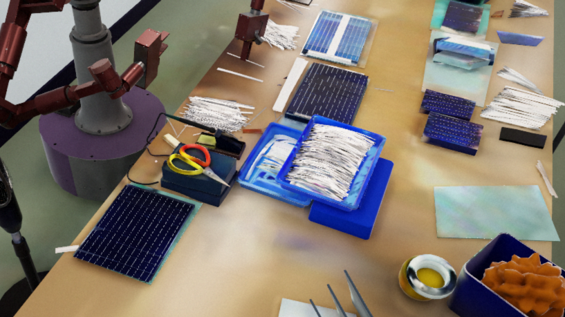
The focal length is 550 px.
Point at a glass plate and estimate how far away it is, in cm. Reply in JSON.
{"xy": [471, 205], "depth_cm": 164.3}
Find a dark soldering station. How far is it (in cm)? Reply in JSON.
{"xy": [223, 166], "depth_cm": 155.9}
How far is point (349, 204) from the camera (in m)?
1.535
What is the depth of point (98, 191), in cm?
243.9
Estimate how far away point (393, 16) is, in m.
2.406
